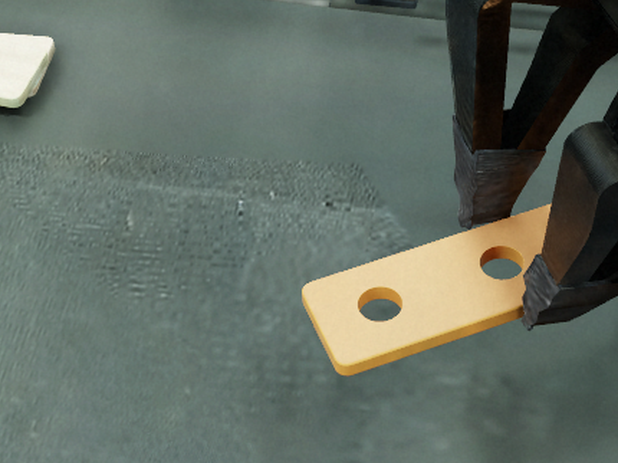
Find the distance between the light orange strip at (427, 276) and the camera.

48.2 cm

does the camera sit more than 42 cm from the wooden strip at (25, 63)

yes

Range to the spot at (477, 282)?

47.9 cm

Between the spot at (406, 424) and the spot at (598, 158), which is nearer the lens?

the spot at (598, 158)

